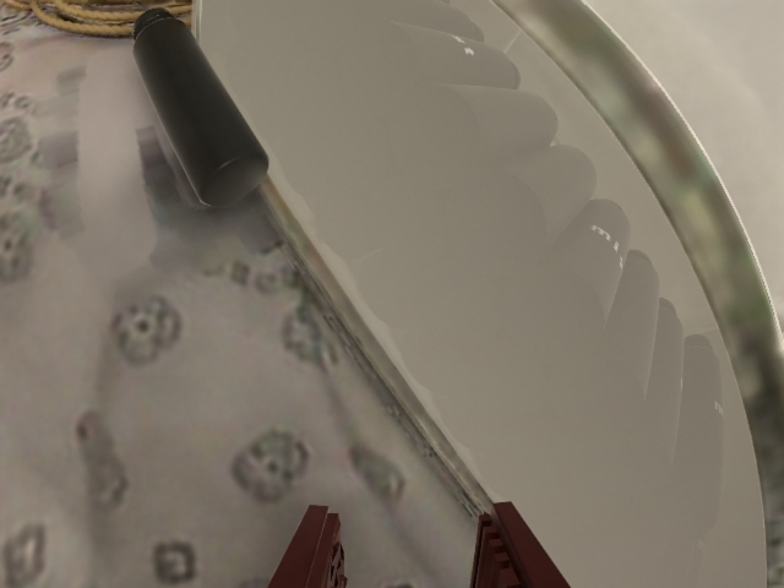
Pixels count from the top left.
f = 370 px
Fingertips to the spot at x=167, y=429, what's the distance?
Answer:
61 mm
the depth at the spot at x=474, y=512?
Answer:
111 mm
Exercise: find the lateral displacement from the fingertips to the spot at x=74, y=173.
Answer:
96 mm left
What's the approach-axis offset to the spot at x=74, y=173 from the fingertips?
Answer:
17 mm
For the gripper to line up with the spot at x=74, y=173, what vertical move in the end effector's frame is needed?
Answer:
86 mm up
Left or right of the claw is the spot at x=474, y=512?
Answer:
right
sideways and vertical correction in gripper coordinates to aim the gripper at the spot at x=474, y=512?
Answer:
25 mm right and 24 mm down
